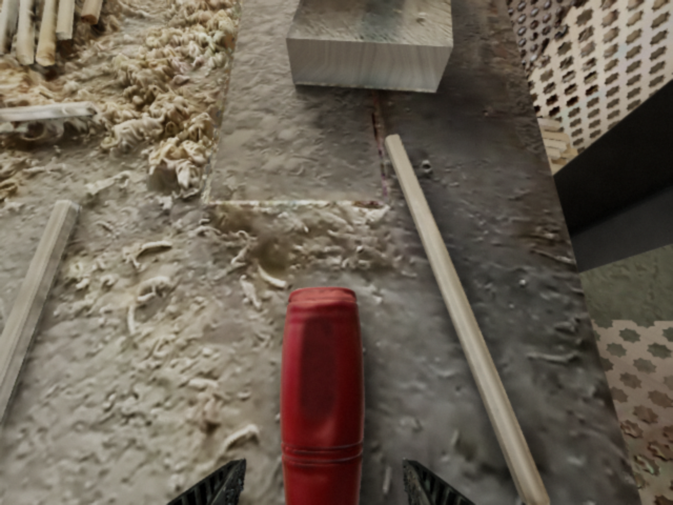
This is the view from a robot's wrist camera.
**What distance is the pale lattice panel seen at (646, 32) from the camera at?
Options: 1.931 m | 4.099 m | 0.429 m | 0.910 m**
0.910 m

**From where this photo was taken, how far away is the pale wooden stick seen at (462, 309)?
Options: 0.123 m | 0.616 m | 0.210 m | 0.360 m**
0.123 m

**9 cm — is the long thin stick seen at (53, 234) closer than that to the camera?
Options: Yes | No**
No

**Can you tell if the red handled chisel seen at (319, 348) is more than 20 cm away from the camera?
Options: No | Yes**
No

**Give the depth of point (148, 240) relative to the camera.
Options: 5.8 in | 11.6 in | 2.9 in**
5.8 in

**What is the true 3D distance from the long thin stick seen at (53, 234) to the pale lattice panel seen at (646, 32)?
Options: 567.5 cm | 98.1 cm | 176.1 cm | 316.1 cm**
176.1 cm

